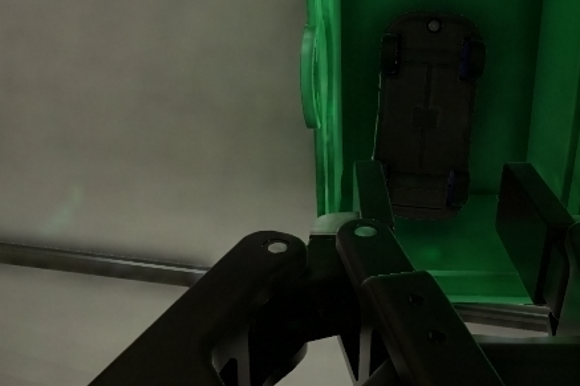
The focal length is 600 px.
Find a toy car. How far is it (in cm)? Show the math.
Pixel: (447, 63)
Endpoints: (420, 220), (436, 10)
Span in the image = √((436 - 420)² + (220 - 10)²) = 211 px
Real span ≈ 6.9 cm
Distance from the camera = focal length · real span / span in the image = 600 · 6.9 / 211 = 19.6 cm
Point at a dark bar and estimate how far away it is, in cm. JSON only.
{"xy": [138, 269], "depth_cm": 26.2}
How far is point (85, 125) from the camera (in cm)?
24.5
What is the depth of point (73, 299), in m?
0.287
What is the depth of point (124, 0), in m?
0.220
